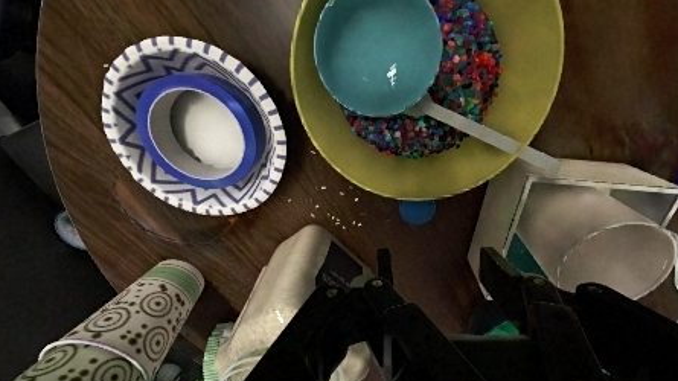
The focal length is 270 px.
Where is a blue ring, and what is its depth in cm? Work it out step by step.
Position in the image: (188, 171)
Endpoints: (160, 167), (239, 88)
Size in pixels = √((239 − 160)² + (167 − 88)²) = 112 px
Physical size ≈ 10.1 cm
Distance = focal length × physical size ÷ size in pixels = 270 × 10.1 ÷ 112 = 24.3 cm
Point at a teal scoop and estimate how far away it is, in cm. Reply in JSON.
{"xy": [370, 48], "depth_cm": 20.1}
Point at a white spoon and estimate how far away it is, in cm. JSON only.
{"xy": [424, 104], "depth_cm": 21.3}
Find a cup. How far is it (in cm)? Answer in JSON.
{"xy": [147, 305], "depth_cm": 26.3}
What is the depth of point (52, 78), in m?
0.242
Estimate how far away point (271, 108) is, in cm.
21.7
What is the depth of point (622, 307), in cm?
9.6
